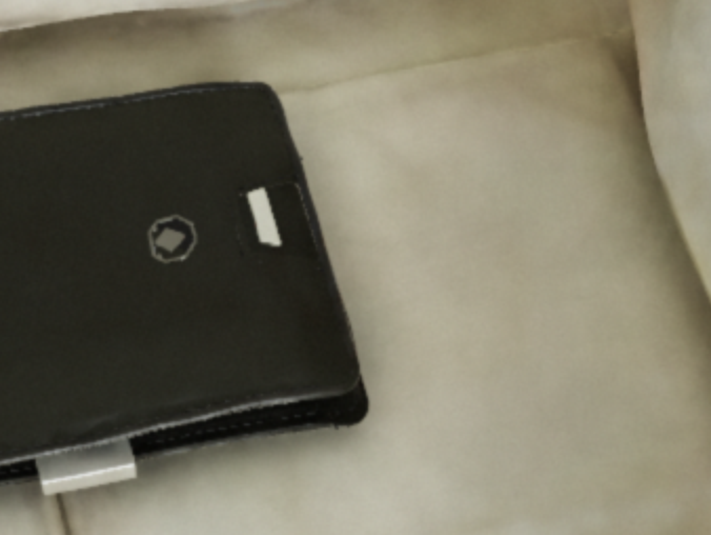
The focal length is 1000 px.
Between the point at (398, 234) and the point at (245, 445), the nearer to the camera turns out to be the point at (245, 445).
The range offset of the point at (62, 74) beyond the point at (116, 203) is forty-eight millimetres.
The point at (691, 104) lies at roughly two hundred fifty millimetres from the camera.
